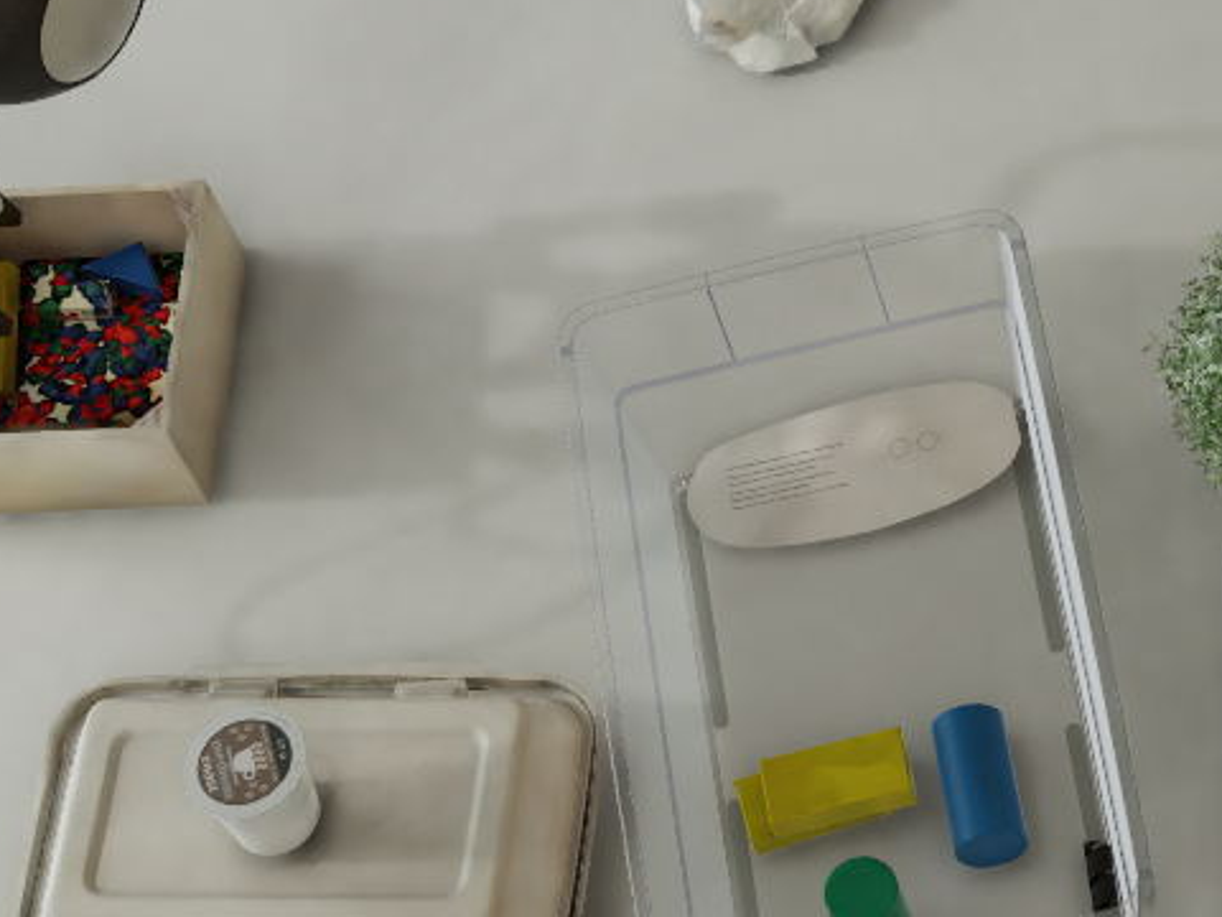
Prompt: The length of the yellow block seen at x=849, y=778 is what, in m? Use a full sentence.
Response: The actual length of the yellow block seen at x=849, y=778 is close to 0.06 m.

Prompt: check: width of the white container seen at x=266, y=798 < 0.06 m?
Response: Yes

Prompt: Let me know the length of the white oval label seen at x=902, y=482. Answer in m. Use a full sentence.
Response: Measured end to end, the white oval label seen at x=902, y=482 is approximately 0.14 m.

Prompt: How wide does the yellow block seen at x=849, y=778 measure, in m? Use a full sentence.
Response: For the yellow block seen at x=849, y=778, the width is 0.03 m.

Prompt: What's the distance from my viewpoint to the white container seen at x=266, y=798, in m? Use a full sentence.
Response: Judging by eye, the white container seen at x=266, y=798 is 2.07 m from the camera.

